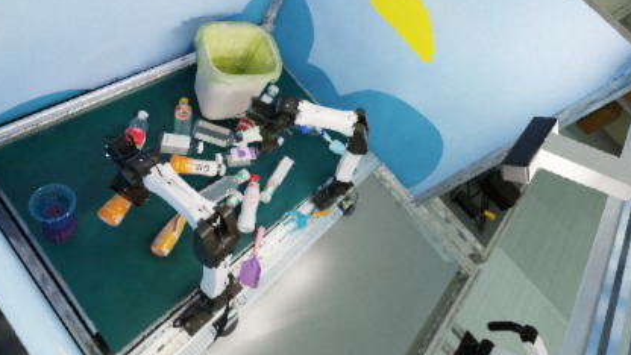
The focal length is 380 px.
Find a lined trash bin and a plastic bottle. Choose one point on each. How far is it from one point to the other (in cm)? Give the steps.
Lined trash bin: pixel (260, 64), depth ≈ 142.6 cm
Plastic bottle: pixel (232, 153), depth ≈ 136.3 cm
Gap in the image plane ≈ 34.2 cm
Depth gap = 142.6 - 136.3 = 6.3 cm
Distance = √(gap in the image plane² + depth gap²) = √(34.2² + 6.3²) = 34.8 cm
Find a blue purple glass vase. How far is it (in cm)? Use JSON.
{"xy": [58, 231], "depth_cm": 98.8}
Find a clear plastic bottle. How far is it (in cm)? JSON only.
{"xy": [210, 193], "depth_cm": 125.9}
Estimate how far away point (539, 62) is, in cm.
112.1
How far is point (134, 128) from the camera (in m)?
1.262
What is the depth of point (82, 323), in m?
1.067
